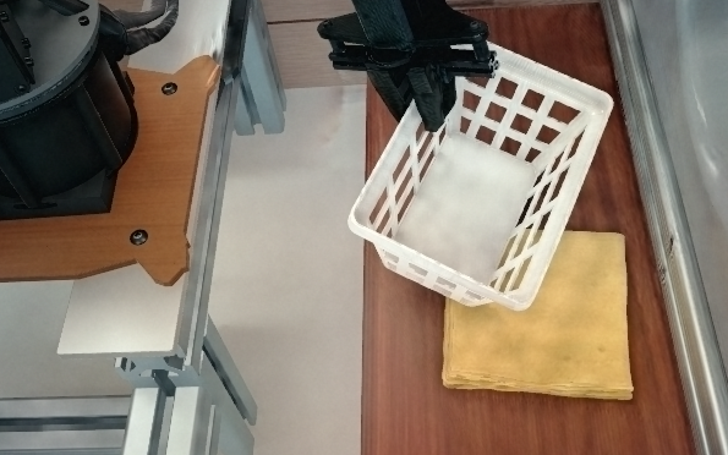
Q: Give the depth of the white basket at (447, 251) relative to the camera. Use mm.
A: 487 millimeters.
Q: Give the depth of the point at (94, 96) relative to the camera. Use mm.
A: 396 millimeters.
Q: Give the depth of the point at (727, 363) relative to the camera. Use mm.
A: 402 millimeters.
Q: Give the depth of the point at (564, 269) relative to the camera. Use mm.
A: 484 millimeters.
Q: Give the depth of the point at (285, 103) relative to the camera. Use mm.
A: 699 millimeters.
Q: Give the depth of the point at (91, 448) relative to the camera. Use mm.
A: 522 millimeters.
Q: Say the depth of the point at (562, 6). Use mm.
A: 622 millimeters.
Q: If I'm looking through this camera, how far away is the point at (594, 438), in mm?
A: 434 millimeters.
